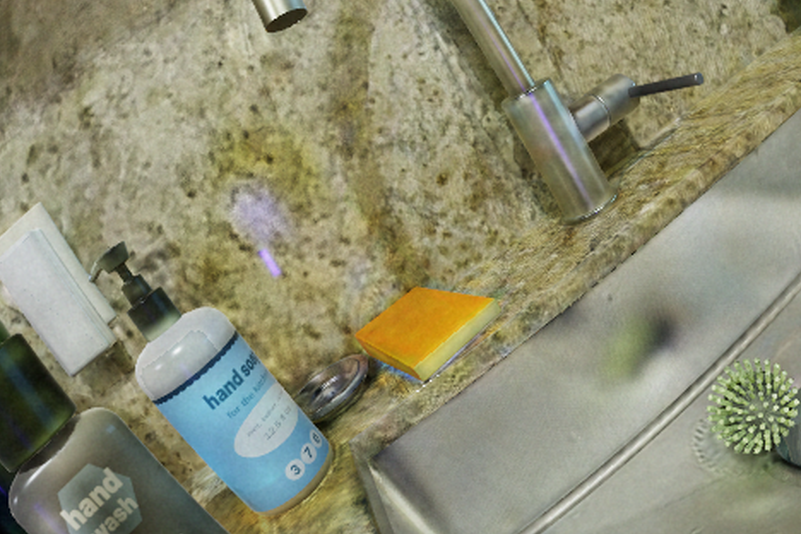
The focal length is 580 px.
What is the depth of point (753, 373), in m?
0.371
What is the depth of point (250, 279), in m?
0.436
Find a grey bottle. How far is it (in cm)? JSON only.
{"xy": [96, 469], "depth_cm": 19.0}
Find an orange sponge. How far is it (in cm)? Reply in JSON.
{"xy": [413, 332], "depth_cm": 40.1}
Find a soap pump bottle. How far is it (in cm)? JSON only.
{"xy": [230, 437], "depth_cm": 28.6}
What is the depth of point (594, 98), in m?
0.446
